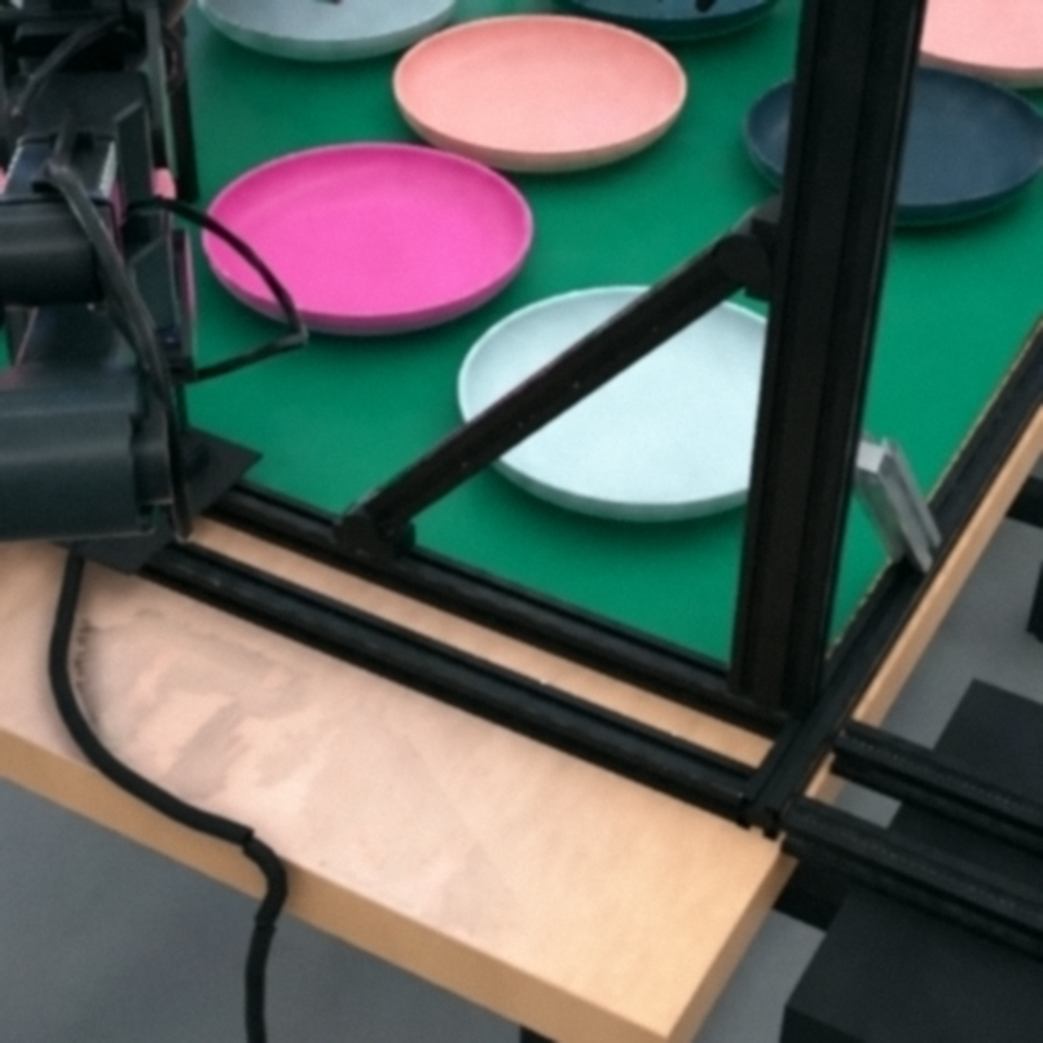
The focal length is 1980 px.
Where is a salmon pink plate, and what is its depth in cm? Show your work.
Location: (492, 100)
Opposite edges: (394, 93), (684, 93)
Size in the image = 684 - 394 = 290 px
Real size ≈ 19.7 cm
Depth = focal length × real size / size in the image = 1980 × 19.7 / 290 = 134.5 cm
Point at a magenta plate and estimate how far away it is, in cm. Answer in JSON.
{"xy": [370, 276], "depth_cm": 119.4}
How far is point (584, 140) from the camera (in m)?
1.326
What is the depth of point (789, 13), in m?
1.495
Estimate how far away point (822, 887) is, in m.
0.895
